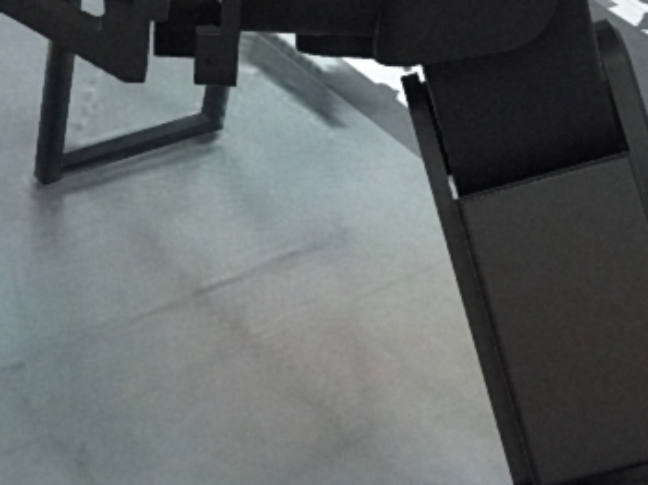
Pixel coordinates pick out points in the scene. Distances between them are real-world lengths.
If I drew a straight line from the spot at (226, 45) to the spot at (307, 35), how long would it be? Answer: 53 mm
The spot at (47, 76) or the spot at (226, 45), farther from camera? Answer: The spot at (47, 76)
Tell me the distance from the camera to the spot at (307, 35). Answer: 468 mm
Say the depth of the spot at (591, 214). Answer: 459 mm
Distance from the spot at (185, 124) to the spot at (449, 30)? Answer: 1854 mm
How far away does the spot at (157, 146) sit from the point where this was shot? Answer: 2237 mm
